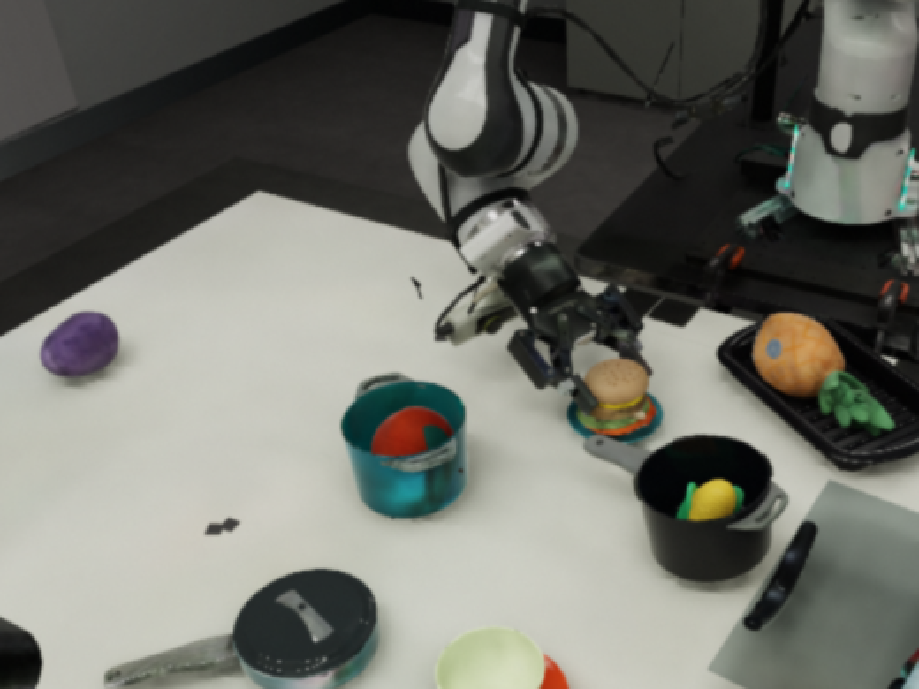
**Set the gripper width for the cookware at x=267, y=631: how wide is it?**
11.2 cm

